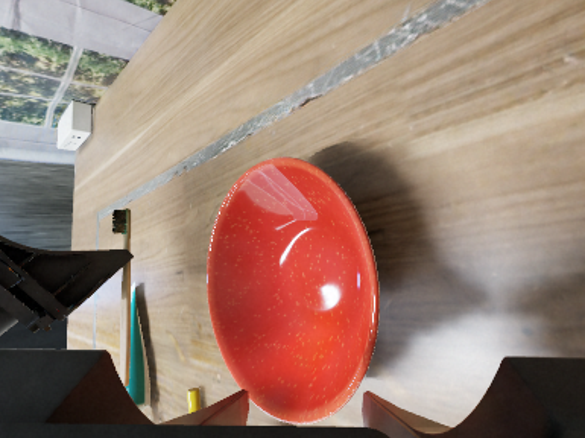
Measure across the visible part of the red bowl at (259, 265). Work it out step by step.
Actual span ≈ 16.2 cm
Opposite edges: (293, 158), (293, 424)
Apparent span = 424 - 158 = 266 px
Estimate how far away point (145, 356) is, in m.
0.448
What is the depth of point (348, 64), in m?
0.254
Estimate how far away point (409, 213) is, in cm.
21.0
